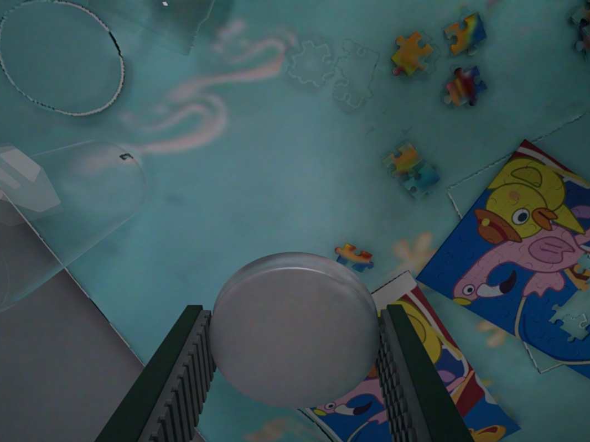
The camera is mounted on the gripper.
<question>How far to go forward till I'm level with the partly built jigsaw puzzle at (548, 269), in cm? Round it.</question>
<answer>I'd say 11 cm.</answer>
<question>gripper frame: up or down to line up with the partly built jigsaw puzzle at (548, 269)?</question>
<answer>It's down in the gripper's frame.</answer>
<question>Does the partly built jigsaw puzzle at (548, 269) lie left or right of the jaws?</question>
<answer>Right, no doubt.</answer>
